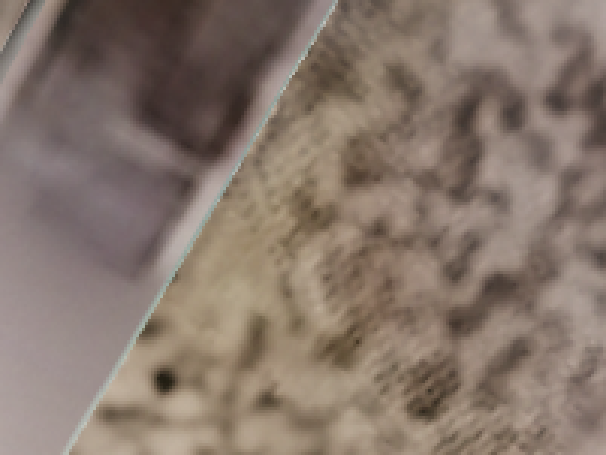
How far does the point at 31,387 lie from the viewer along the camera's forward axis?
0.374 ft

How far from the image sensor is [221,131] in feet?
0.36

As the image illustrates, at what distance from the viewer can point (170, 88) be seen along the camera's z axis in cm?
10.8

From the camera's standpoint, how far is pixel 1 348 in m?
0.11

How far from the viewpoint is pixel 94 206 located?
4.33 inches

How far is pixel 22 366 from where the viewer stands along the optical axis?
11.3cm

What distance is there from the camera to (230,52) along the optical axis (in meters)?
0.11

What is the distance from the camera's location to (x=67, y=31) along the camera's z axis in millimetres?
105

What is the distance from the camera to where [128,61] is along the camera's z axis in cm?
10.7
